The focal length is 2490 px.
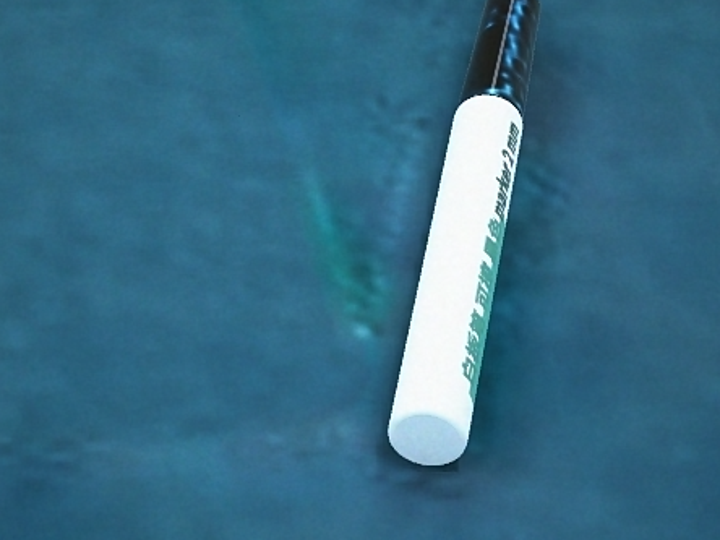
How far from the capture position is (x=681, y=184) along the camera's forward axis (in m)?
0.55

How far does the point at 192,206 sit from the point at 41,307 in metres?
0.04

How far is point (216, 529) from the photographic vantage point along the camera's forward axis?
469mm

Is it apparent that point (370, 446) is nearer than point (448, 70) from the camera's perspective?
Yes

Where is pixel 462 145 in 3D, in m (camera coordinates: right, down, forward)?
(0.022, -0.027, 0.535)

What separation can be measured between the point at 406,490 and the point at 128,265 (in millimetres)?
88

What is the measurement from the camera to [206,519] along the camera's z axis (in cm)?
47.1

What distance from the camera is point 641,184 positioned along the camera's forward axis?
0.55 m

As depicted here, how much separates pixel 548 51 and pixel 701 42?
0.04 meters

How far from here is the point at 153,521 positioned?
18.51 inches

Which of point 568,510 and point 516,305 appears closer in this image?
point 568,510

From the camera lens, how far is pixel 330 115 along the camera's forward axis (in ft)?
1.86

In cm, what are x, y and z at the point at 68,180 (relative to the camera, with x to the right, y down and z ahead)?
(-6.4, -2.0, 54.8)

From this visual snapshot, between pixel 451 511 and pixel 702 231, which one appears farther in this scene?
pixel 702 231

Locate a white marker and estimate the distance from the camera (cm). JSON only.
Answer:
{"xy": [490, 148], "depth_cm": 53.4}

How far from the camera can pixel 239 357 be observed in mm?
505

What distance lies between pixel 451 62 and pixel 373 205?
5.6 centimetres

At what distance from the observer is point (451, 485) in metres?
0.48
